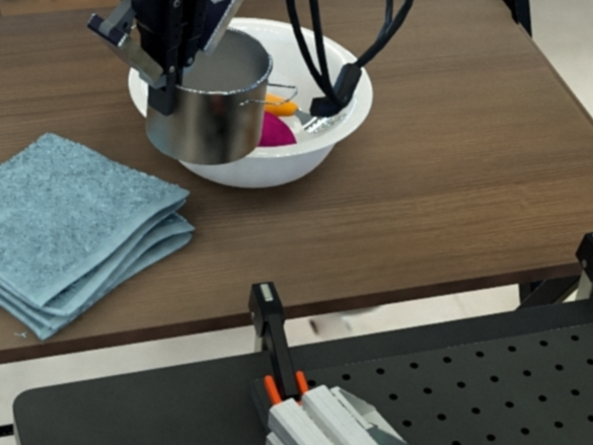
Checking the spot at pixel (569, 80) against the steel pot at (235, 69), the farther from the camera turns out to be the spot at pixel (569, 80).
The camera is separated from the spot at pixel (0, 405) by 1.92 meters.
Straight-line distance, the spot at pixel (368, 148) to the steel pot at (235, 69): 0.21 meters.
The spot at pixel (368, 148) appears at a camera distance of 1.28 meters.
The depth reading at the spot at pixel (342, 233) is 1.19 meters.
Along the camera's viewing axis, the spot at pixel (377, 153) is 1.28 meters out.
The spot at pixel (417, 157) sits 1.28 meters from the camera.
